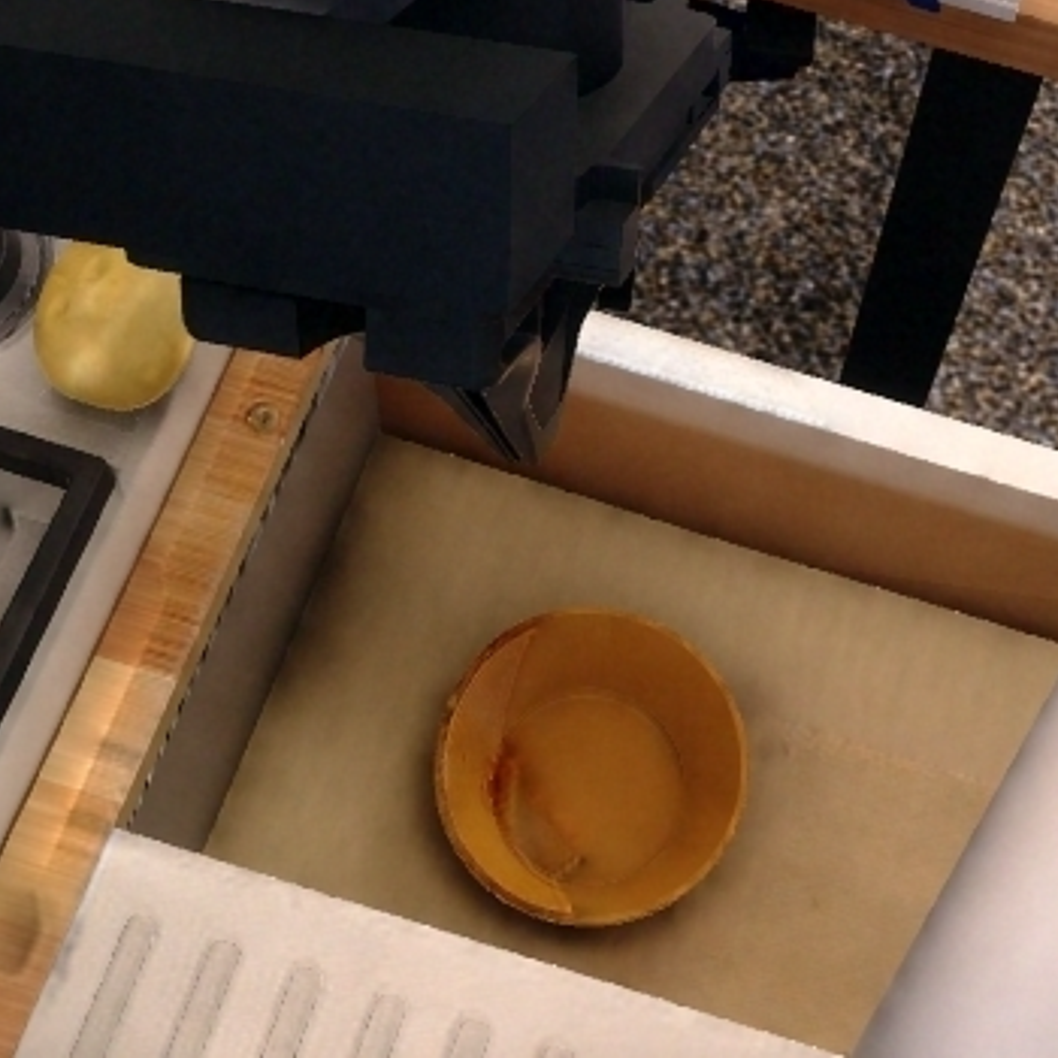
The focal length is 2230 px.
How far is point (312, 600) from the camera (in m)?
0.596
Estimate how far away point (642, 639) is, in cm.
57.9
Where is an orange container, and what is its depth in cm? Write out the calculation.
Pixel: (600, 793)
Opposite edges: (592, 608), (592, 924)
Span in pixels = 924 − 608 = 316 px
Physical span ≈ 8.0 cm
Depth = focal length × physical span / span in pixels = 2230 × 8.0 / 316 = 56.5 cm
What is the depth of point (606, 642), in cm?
58.1
